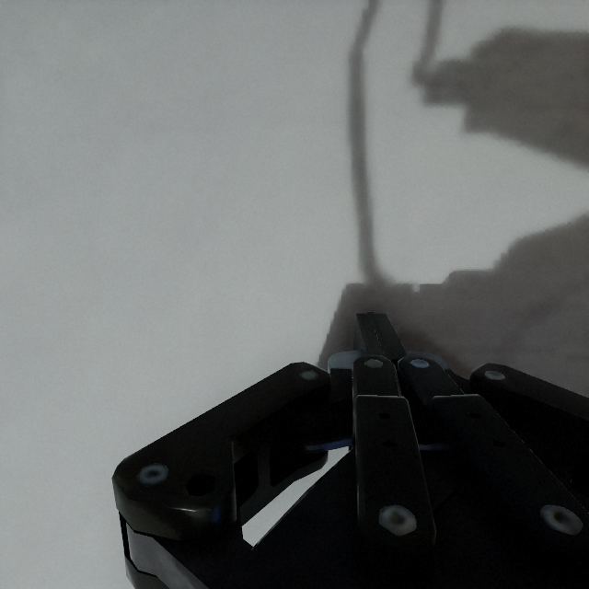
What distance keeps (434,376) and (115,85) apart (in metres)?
0.212

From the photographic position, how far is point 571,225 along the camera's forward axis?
0.667 feet

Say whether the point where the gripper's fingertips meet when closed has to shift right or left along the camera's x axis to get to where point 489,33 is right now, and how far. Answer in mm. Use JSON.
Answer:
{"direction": "right", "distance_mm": 80}

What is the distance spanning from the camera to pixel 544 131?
0.226 metres

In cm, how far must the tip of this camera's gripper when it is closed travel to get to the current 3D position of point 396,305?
2.3

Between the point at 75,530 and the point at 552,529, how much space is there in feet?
0.470

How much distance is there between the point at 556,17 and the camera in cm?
26.0

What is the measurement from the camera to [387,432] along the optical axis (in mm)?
91

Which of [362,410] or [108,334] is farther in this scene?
[108,334]

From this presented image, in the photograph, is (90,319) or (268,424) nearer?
(268,424)

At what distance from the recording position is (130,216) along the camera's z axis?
20.1cm

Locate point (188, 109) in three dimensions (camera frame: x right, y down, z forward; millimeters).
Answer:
(-52, -91, 227)

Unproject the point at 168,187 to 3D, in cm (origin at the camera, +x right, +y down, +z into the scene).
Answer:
(-5.6, -4.8, 20.8)

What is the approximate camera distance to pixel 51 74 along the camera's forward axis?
0.771 feet

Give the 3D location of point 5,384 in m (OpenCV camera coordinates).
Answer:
(-0.107, 0.033, 0.170)

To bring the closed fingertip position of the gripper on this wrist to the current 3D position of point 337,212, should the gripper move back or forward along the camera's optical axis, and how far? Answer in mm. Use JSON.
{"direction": "forward", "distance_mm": 31}

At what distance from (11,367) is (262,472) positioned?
0.390ft

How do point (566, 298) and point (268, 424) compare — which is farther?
point (566, 298)

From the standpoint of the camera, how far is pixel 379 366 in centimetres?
12.4

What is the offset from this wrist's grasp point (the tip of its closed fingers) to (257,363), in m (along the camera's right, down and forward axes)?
(-0.042, 0.010, 0.003)

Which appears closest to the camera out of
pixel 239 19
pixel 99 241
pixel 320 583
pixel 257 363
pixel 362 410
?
pixel 320 583

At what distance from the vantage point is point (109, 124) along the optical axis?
0.728 ft

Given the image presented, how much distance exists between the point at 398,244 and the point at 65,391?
0.471 ft

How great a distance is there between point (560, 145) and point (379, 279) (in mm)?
117

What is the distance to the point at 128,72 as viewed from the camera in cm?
23.7

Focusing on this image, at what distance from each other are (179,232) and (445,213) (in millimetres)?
117

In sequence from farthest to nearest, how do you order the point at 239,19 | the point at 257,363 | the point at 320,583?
the point at 239,19
the point at 257,363
the point at 320,583
